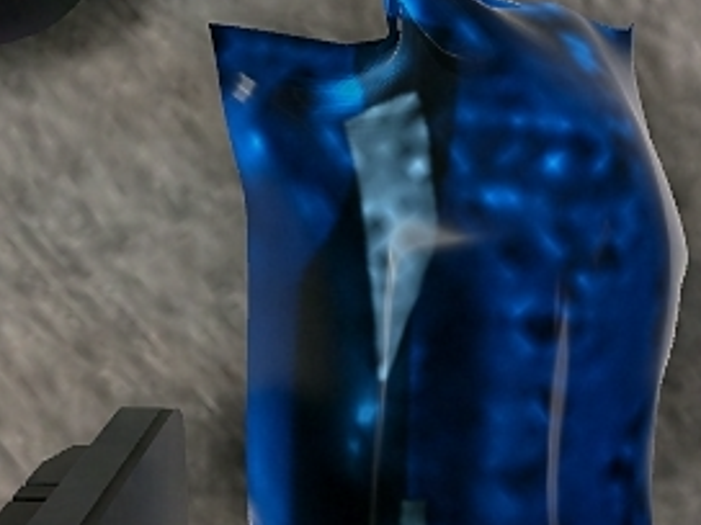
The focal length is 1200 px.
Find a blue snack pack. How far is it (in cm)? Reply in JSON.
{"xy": [480, 310], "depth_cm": 12.5}
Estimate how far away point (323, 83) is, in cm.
13.1
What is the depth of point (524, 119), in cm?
12.6
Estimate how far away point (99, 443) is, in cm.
13.4
